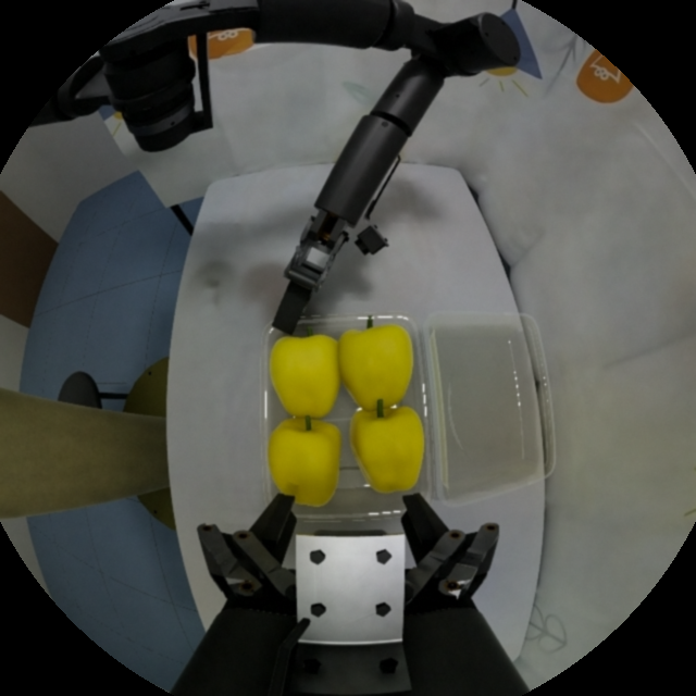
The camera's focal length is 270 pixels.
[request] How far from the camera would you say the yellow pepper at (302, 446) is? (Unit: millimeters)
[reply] approximately 214 mm
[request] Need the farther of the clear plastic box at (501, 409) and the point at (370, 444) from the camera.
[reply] the clear plastic box at (501, 409)
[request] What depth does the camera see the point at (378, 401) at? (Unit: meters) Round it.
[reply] approximately 0.24 m
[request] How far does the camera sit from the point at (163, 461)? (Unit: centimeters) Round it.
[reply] approximately 37 cm
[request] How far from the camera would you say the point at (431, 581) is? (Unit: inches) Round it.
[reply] approximately 3 in
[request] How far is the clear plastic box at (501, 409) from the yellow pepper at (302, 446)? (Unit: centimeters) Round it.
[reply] approximately 24 cm
